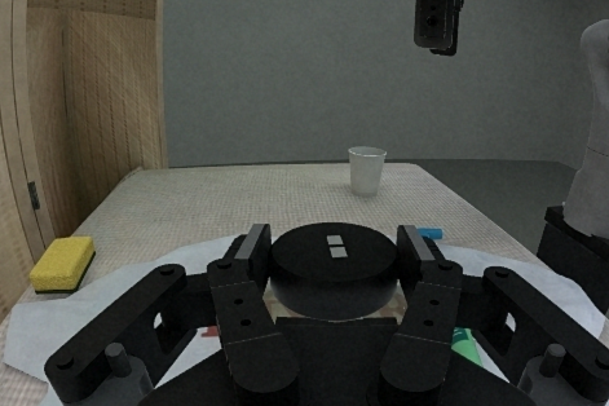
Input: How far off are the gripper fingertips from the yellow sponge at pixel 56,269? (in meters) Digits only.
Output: 0.382
